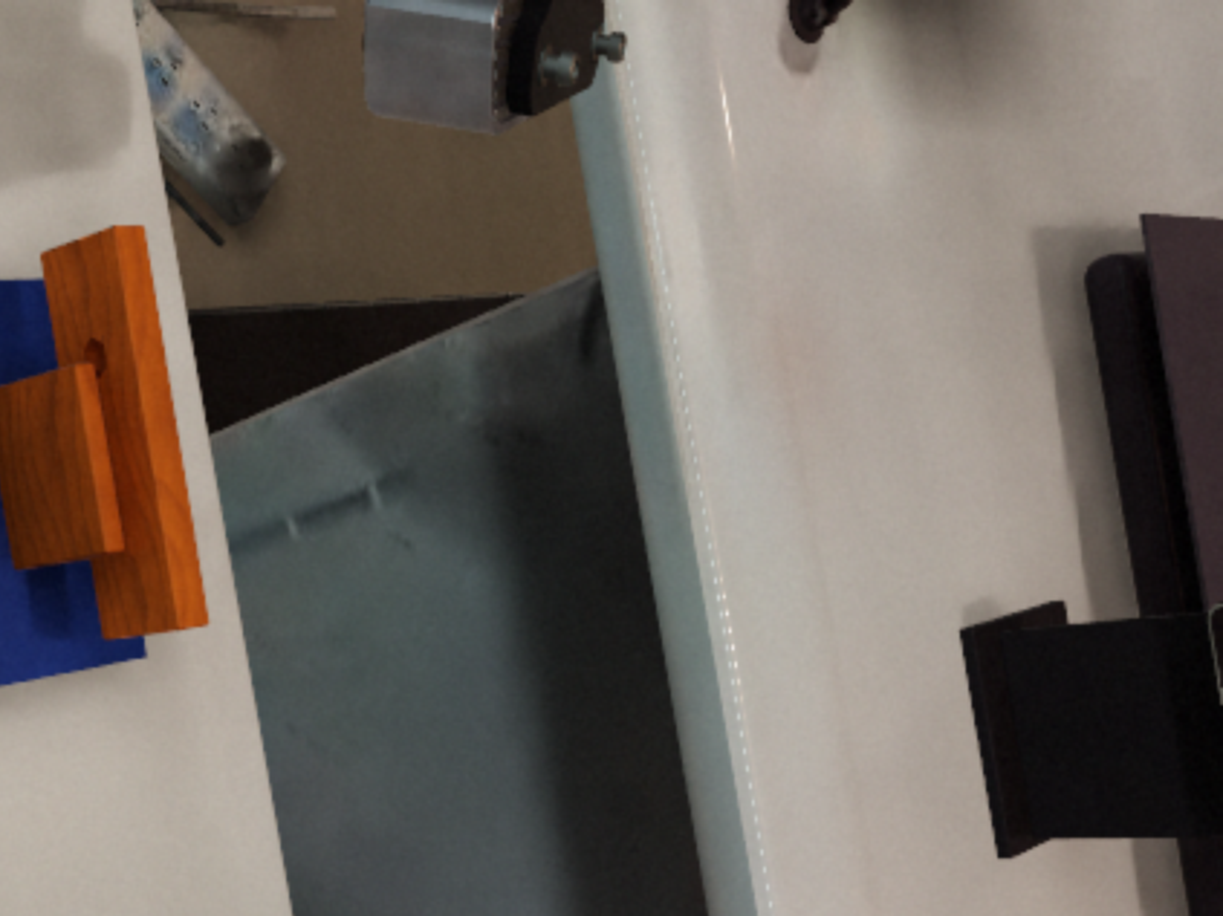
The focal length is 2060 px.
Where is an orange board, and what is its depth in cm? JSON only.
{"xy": [91, 278], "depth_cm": 40.7}
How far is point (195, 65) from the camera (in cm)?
142.0
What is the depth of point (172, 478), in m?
0.40
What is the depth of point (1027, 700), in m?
0.71
